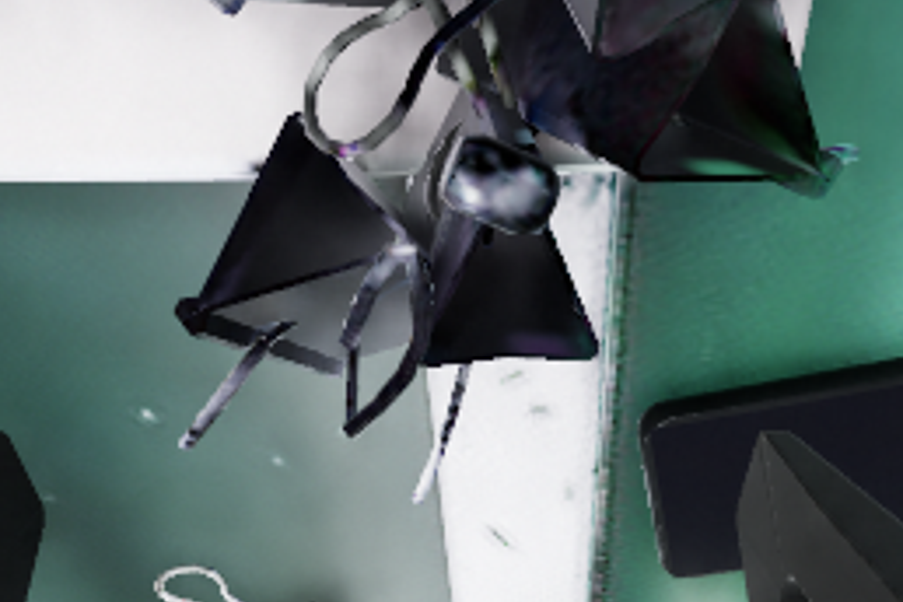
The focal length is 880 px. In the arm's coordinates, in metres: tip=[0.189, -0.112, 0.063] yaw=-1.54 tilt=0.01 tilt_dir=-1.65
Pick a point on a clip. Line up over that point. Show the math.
Clip: at (313, 264)
Where the gripper would land: (403, 282)
Error right in the picture ~ -0.015 m
Error up in the picture ~ -0.008 m (as if seen from straight overhead; perspective puts the point's pixel above the landing spot)
Picture right, in the arm's axes = (cos(yaw), sin(yaw)) = (cos(-1.54), sin(-1.54)) = (0.031, -1.000)
Picture up, in the arm's axes = (-sin(yaw), cos(yaw)) = (1.000, 0.031)
Move = error right * picture right + error up * picture up = -0.015 * (0.031, -1.000) + (-0.008) * (1.000, 0.031) = (-0.008, 0.015) m
Target = tip + move = (0.189, -0.112) + (-0.008, 0.015) = (0.181, -0.097) m
Length of the move = sqrt((-0.008)**2 + 0.015**2) = 0.017 m
Lined up before moving (within 0.02 m)? 0.017 < 0.02, so yes
